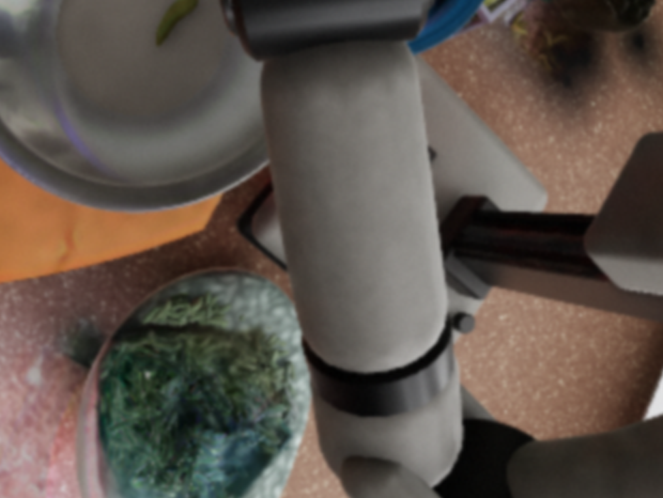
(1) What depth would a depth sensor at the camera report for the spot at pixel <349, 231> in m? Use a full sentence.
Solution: The spot at pixel <349, 231> has a depth from the camera of 0.191 metres.
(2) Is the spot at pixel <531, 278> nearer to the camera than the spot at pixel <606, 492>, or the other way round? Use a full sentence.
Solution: Looking at the spot at pixel <606, 492> and the spot at pixel <531, 278>, what sits nearer the lens is the spot at pixel <606, 492>.
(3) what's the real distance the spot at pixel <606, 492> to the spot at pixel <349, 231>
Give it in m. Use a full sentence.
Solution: Between the spot at pixel <606, 492> and the spot at pixel <349, 231>, the distance is 0.177 metres.
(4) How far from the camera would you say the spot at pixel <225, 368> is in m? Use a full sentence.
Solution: Seen from the camera, the spot at pixel <225, 368> lies at a depth of 0.999 metres.
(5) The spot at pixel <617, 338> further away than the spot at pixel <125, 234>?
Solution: yes
